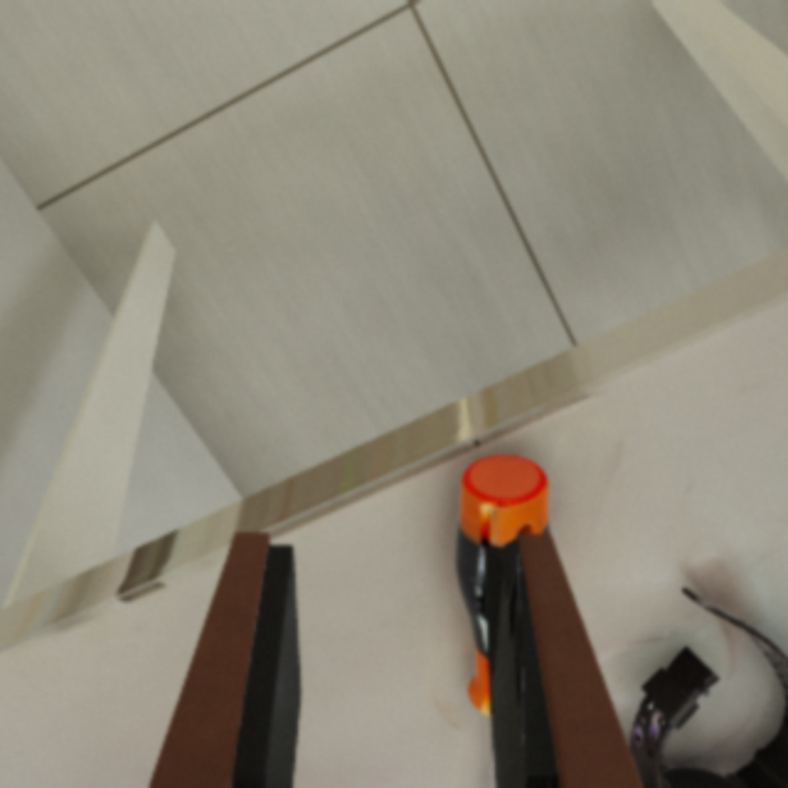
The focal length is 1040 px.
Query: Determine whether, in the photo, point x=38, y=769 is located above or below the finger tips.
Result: below
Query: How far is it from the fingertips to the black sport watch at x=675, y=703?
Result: 29.2cm
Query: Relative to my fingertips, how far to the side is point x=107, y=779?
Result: left: 11.9cm
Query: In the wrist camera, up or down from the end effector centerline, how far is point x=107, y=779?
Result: down: 27.0cm
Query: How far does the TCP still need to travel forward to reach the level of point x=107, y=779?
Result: 20.5cm
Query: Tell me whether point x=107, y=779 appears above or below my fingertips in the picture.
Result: below
